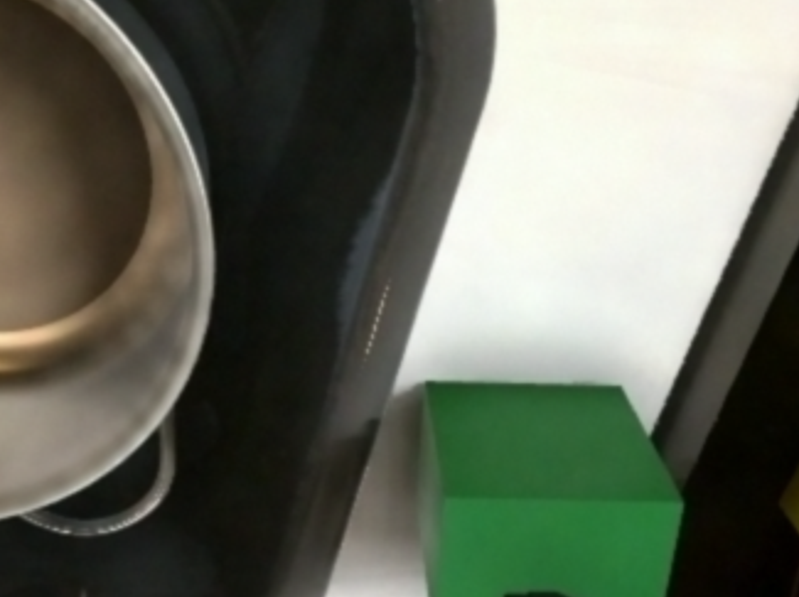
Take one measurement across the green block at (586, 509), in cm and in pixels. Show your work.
Real size ≈ 4.6 cm
Edges: (418, 507), (683, 511)
Size in the image = √((683 − 418)² + (511 − 507)²) = 265 px
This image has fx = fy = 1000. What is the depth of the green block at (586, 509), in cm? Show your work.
Distance from the camera = focal length × real size ÷ size in the image = 1000 × 4.6 ÷ 265 = 17.4 cm
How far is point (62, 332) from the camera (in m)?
0.244
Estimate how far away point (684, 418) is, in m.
0.187
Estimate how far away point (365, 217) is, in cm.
17.9
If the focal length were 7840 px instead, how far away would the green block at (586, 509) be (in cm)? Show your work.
Distance from the camera = focal length × real size ÷ size in the image = 7840 × 4.6 ÷ 265 = 136.1 cm
